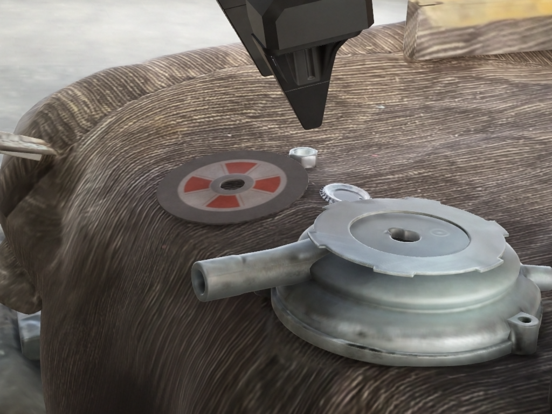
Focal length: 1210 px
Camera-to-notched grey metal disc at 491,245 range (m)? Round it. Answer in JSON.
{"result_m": 0.62}
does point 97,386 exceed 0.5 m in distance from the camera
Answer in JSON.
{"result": true}
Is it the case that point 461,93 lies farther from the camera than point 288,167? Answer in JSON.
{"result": true}
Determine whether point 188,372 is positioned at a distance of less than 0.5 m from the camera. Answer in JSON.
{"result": false}
